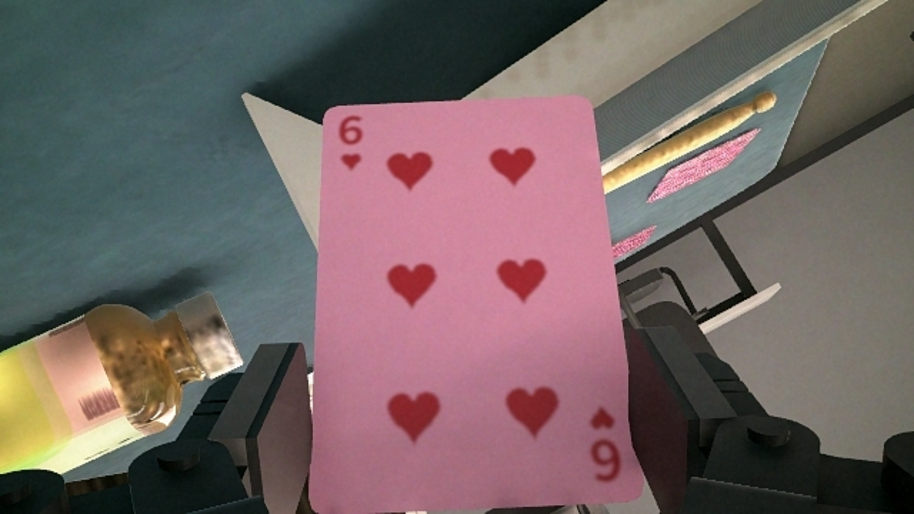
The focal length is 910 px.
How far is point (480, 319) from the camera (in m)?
0.168
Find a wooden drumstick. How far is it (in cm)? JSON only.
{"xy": [714, 130], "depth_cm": 67.1}
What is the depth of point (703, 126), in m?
0.671
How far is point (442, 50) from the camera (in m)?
0.370
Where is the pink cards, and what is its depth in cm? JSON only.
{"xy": [720, 156], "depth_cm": 82.0}
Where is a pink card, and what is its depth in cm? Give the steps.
Location: (466, 401)
Edge pixels: (315, 311), (618, 298)
Apparent size = √((618 - 315)² + (311 - 298)²) = 303 px
Physical size ≈ 5.7 cm
Distance = focal length · physical size / apparent size = 910 · 5.7 / 303 = 17.1 cm
